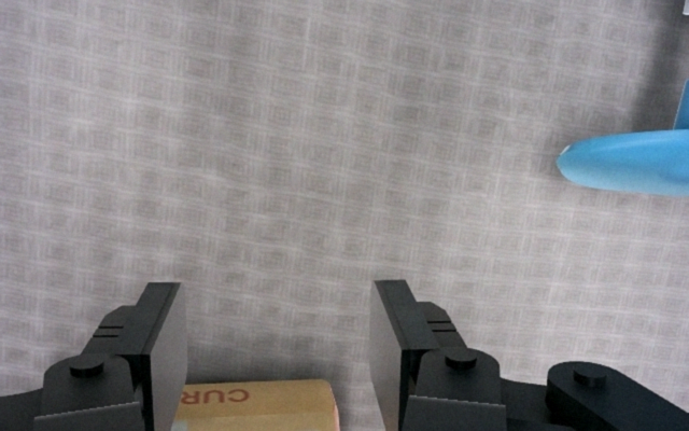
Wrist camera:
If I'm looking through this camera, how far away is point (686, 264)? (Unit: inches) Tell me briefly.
Around 9.0 in.

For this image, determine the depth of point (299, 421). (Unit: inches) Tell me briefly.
About 7.8 in from the camera.

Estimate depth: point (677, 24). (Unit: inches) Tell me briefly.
8.2 in, roughly.

